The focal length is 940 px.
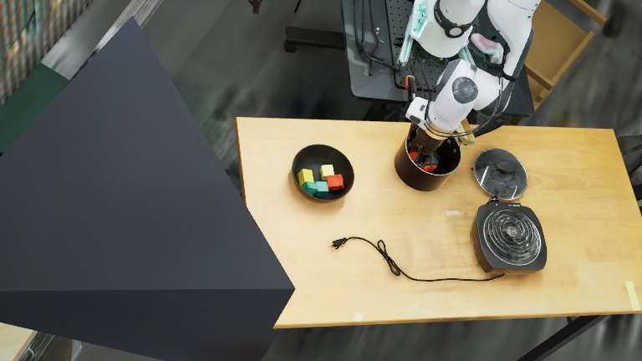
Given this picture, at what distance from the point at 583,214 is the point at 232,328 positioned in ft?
5.173

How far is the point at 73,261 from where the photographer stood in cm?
132.3

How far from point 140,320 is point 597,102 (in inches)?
118.61

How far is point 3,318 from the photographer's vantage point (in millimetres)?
1382

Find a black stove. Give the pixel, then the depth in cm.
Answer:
(504,241), 249.7 cm

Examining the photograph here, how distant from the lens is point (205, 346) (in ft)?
4.906

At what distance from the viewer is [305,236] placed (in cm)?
243.3

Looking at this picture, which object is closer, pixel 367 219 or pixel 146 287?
pixel 146 287

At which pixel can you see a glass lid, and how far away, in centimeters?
[487,170], 267.1 centimeters

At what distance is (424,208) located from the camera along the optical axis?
257.9 centimetres

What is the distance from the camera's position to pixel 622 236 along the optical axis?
272.3cm

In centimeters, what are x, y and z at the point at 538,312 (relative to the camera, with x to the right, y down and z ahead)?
(58.6, 35.4, 251.9)

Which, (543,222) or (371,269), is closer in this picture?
(371,269)

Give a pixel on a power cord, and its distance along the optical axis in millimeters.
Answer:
(342, 241), 2437 millimeters

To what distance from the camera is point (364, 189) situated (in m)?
2.556

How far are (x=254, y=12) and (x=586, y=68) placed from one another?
7.159 feet

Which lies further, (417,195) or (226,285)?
(417,195)

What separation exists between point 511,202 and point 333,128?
536mm

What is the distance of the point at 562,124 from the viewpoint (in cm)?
386.7

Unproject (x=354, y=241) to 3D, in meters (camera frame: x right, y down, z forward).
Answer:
(0.087, 0.160, 2.467)
